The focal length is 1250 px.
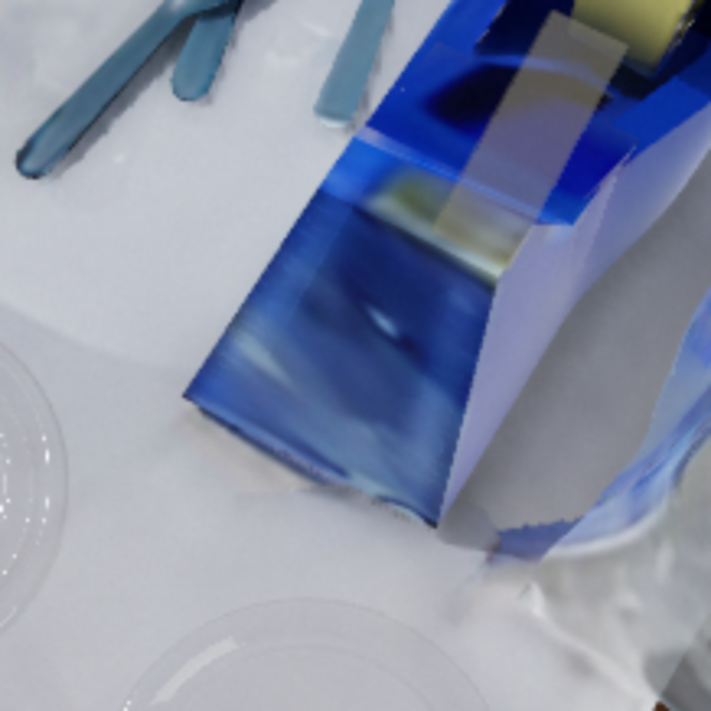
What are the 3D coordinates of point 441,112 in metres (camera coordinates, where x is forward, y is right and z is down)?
(0.219, 0.014, -0.041)

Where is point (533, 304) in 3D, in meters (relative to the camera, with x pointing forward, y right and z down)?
(0.214, 0.030, -0.008)

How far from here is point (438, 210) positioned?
0.581ft

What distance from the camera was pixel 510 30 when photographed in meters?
0.246

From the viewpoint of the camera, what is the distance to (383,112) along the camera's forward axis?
8.53 inches

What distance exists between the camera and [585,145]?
0.221m

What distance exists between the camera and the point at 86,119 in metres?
0.273

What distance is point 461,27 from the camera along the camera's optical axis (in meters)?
0.229

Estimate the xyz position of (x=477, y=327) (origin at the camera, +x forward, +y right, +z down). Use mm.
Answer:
(185, 18, -4)

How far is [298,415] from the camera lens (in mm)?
233

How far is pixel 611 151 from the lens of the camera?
0.221 metres

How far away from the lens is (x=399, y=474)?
9.17 inches
